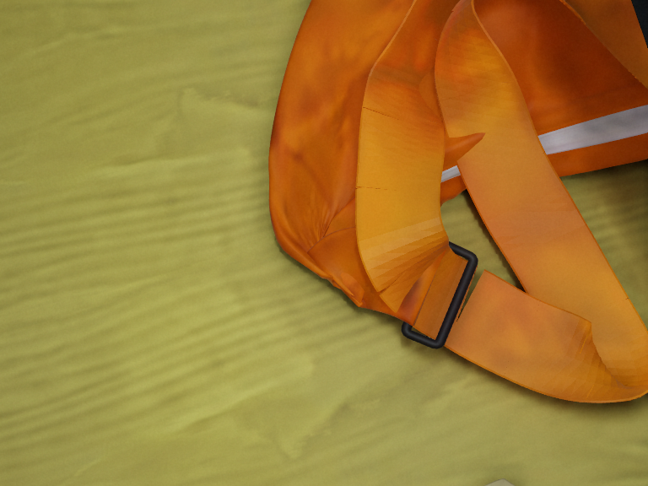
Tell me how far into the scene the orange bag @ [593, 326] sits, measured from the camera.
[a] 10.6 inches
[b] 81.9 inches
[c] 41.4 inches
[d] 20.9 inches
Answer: [c] 41.4 inches
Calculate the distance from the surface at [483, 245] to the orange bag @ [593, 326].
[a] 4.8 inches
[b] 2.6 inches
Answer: [b] 2.6 inches
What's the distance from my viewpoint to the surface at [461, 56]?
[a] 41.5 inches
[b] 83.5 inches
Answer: [a] 41.5 inches
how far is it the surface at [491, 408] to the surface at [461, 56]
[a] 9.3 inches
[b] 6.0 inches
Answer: [b] 6.0 inches
